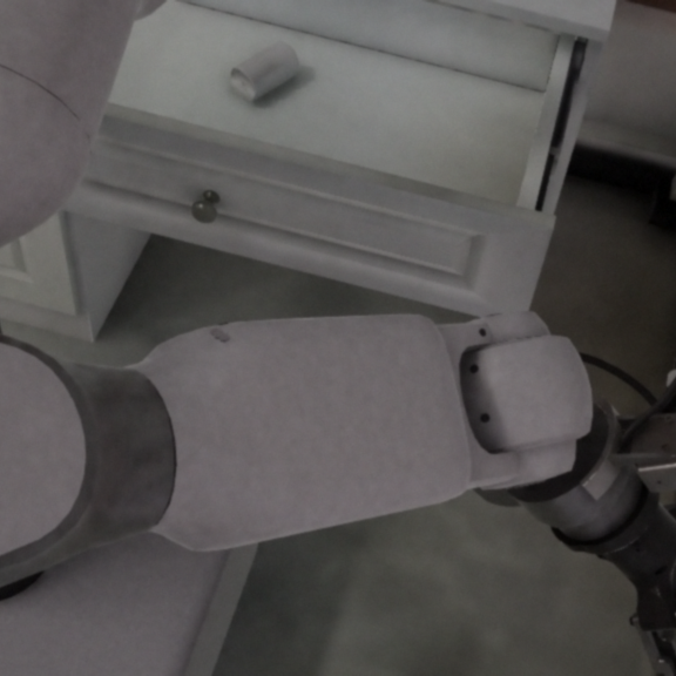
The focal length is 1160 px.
Give me the width of the small white cylinder, please. In centimeters, please. Digits only. Answer: 3.8
I need the length of the small white cylinder. In centimeters, please. Digits only. Answer: 7.1
Give me the range from the camera to the small white cylinder. In centimeters, please. Digits only. Answer: 114.4
